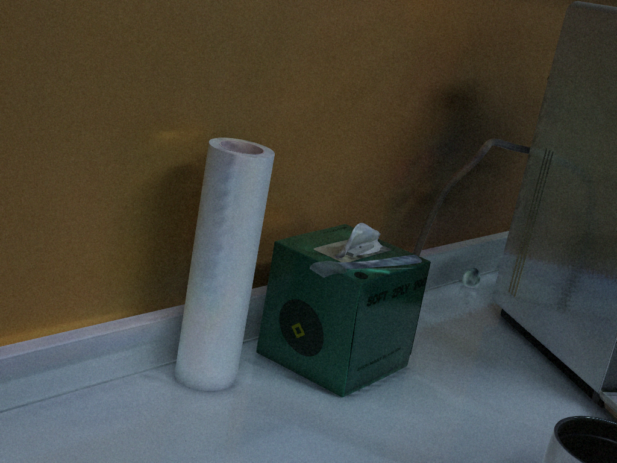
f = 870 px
The estimated depth of the hose located at (431, 215) from the camera is 100.0 centimetres.
The estimated depth of the white tissue located at (356, 245) from the camera is 82.0 centimetres.
The estimated depth of the green tissue box located at (341, 350) from the camera is 79.0 centimetres.
The estimated depth of point (290, 302) from the camera is 81.9 centimetres.
